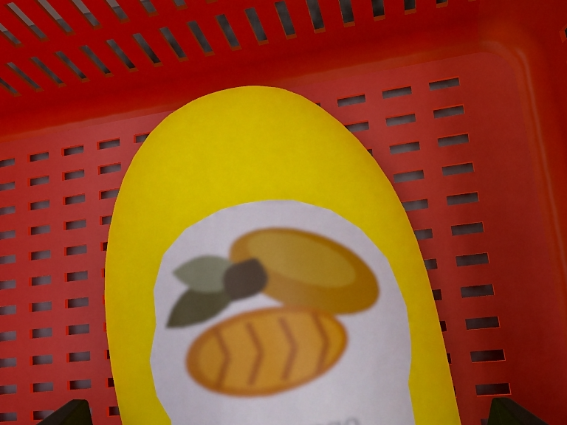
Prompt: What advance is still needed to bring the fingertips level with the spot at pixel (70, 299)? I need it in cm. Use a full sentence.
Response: The forward offset of the spot at pixel (70, 299) from the gripper's fingertips along the tool axis is 5.3 centimeters.

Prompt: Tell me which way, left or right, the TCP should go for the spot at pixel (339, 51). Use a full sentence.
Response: From the hand's current position, the spot at pixel (339, 51) is to the right.

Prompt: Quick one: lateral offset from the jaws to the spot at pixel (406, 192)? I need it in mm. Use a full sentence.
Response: Lining my fingers up with the spot at pixel (406, 192) takes a sideways move of 29 millimeters to the right.

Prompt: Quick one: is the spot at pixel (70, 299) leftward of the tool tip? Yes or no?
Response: yes

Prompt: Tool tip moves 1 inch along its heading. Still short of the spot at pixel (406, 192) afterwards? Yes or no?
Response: yes

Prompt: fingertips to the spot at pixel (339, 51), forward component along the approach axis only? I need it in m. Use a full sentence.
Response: The remaining forward travel before the fingers are even with the spot at pixel (339, 51) is 0.065 meters.

